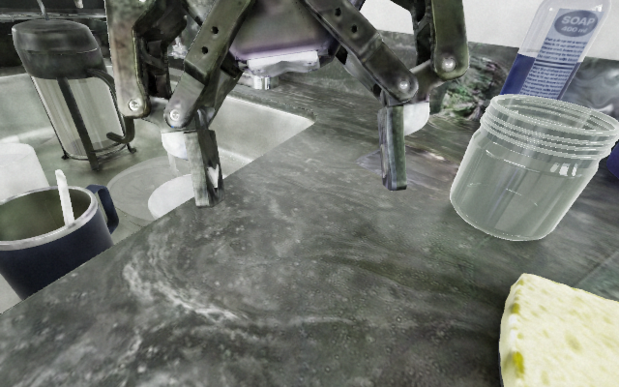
Operator: The white stick at (65, 206): less than 44 centimeters from camera?
Robot: Yes.
Operator: Along the viewing direction, how far away is the clear jar at (532, 190)?
Robot: 17.4 centimeters.
Operator: Which object lies further away from the lens, the french press at (75, 87) or the spot at (418, 314)?
Robot: The french press at (75, 87).
Operator: Which is further into the scene, the spot at (444, 283) or the spot at (103, 371)?
Robot: The spot at (444, 283).
Operator: Give the depth of the spot at (536, 71) relative to the camera.
Robot: 29.5 centimeters.
Operator: Is distance camera to the spot at (309, 34) smaller than 27 centimeters?
Robot: Yes.
Operator: Quick check: how far is the french press at (75, 87) from the spot at (103, 371)?
Robot: 48.3 centimeters.
Operator: camera to the spot at (152, 3) distance pls
Robot: 11.6 centimeters.
